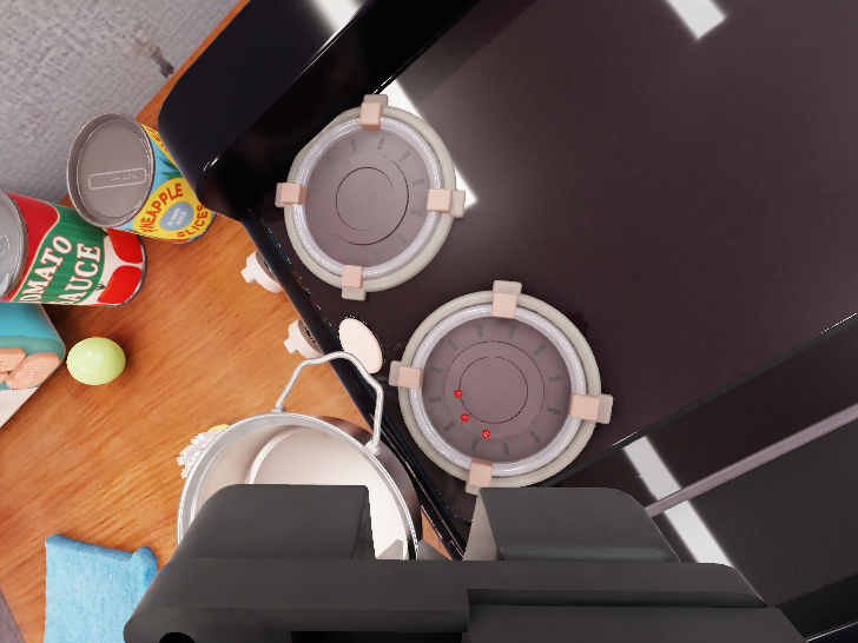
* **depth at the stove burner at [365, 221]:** 197 millimeters
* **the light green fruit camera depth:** 291 millimeters
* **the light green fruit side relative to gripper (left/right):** Left
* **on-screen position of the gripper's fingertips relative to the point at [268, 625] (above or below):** Above
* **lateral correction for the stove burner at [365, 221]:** Left 21 millimeters
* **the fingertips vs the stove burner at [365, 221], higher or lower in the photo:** Lower
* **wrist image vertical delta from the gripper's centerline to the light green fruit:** Up 5 millimeters
